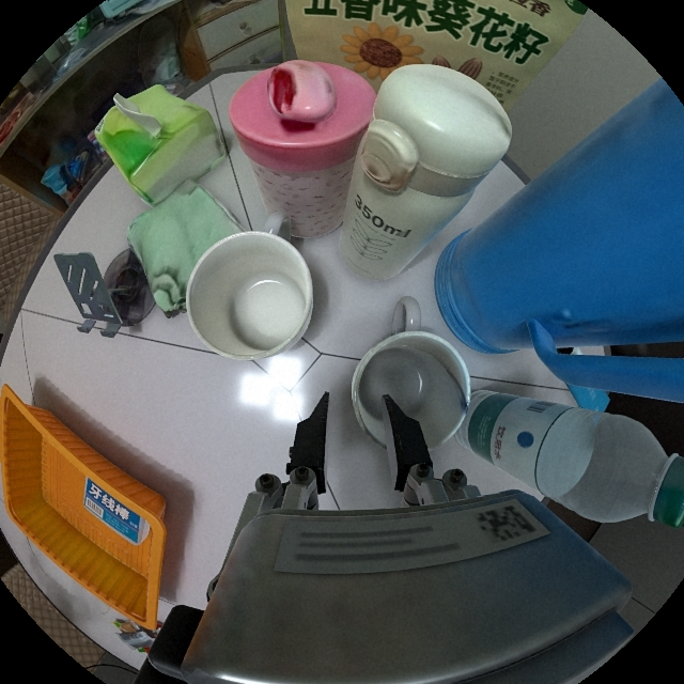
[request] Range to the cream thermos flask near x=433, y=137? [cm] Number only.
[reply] 7.6
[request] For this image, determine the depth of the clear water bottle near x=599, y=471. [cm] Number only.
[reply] 8.4
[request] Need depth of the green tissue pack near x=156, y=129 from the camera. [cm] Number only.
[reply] 14.9
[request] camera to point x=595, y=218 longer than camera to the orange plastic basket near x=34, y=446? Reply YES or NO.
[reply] NO
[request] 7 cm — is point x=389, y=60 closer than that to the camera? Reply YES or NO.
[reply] NO
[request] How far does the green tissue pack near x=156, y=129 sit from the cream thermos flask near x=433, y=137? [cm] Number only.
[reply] 21.7
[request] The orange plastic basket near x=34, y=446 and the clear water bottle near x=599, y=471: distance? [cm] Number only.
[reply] 52.2
